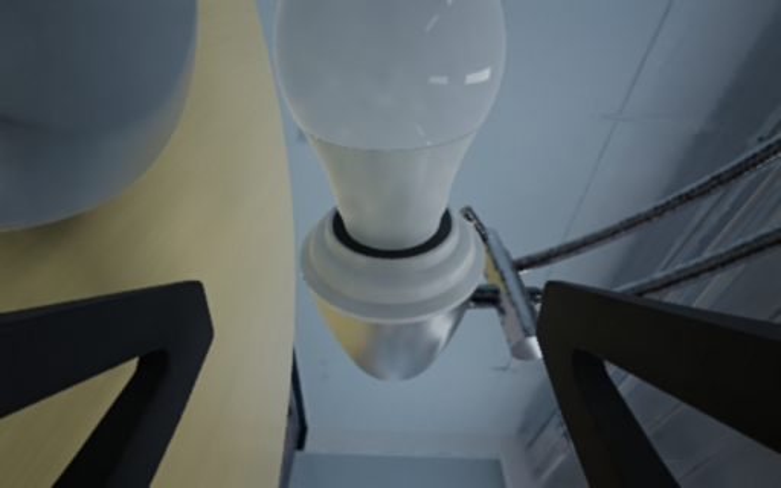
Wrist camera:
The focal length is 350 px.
Does the point at (x=339, y=221) lie left or right of the jaws?
Answer:
left
Is the point at (x=720, y=267) to the gripper's left or to its right?
Answer:
right
Can you tell how far the point at (x=69, y=260) is from the camera? I need it in inches.
Answer:
4.1
Where does the point at (x=69, y=260) sit, left or right, with respect to the gripper?
Answer:
left
Along the gripper's axis, how far is the point at (x=720, y=267) ahead of the jaws? I need it in inches.
Answer:
0.9
Gripper-frame vertical error to the point at (x=339, y=221)? I need it in inches. Positive means down.
Answer:
-0.3
